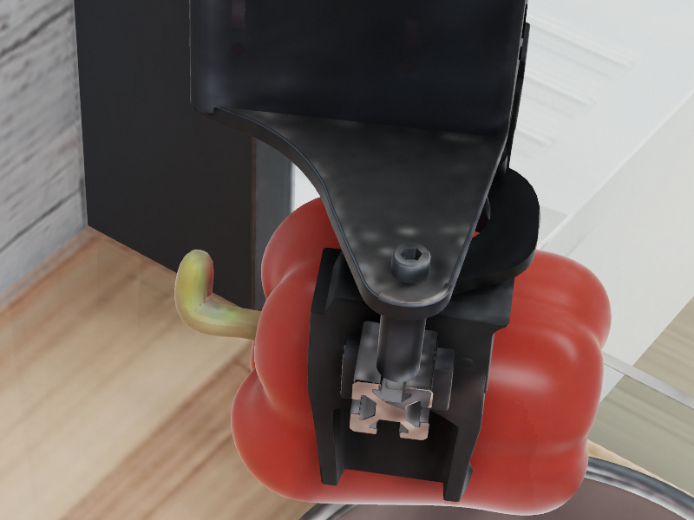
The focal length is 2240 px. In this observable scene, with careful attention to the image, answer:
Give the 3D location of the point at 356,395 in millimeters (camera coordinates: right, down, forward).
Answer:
(1, 19, 312)

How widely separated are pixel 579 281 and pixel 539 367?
0.85 inches

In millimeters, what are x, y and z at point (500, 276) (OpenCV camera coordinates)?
(22, 2, 317)

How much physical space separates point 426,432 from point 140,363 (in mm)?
167

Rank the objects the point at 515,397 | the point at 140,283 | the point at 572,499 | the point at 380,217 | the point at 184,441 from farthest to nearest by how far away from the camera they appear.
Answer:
the point at 140,283 → the point at 184,441 → the point at 572,499 → the point at 515,397 → the point at 380,217

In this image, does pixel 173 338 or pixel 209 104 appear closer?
pixel 209 104

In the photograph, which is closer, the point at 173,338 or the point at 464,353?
the point at 464,353

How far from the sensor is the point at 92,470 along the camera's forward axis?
451mm

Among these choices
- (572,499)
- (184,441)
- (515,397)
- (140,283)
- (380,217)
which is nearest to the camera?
(380,217)

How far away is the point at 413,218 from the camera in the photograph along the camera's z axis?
30.9 cm

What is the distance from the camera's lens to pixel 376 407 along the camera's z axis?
1.027 feet

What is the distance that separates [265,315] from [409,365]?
55mm

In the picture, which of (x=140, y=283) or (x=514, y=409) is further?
(x=140, y=283)

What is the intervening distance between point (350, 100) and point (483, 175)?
22mm

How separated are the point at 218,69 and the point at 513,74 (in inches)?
1.65

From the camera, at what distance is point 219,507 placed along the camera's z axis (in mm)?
445

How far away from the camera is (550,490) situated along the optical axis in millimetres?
367

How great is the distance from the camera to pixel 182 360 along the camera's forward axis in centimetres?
47.4

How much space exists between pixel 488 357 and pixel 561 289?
5.0 centimetres

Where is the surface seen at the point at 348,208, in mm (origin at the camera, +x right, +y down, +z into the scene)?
(0, -7, 310)

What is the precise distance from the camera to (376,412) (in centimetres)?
31.4

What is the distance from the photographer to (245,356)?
47.6 cm

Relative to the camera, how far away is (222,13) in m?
0.314
